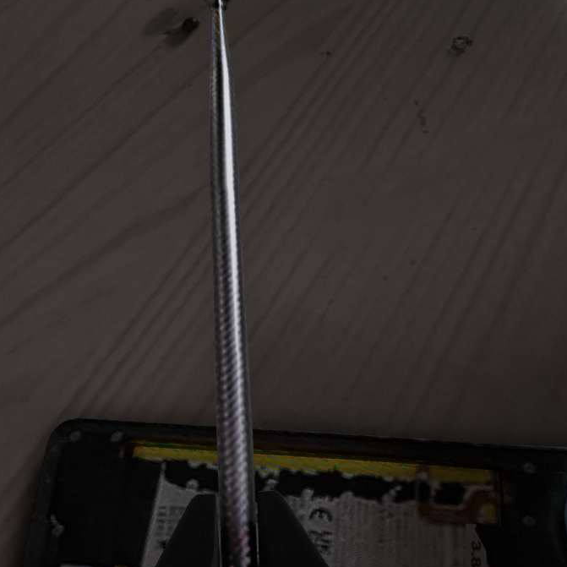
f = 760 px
How far from the camera would you say pixel (444, 487) is? Use millimetres.
Answer:
About 176mm
Camera distance of pixel (472, 482)? Use millimetres.
Answer:
About 176mm
Tell me whether pixel (59, 494) is closer to the camera than pixel (180, 533).
Answer:
No
depth from camera for pixel (84, 421)
Use millimetres.
Answer:
About 187mm
Camera distance of pixel (49, 481)? Use millimetres.
Answer:
About 180mm
Tell me the distance from the viewpoint to pixel (139, 500). Use millimetres.
Answer:
About 177mm
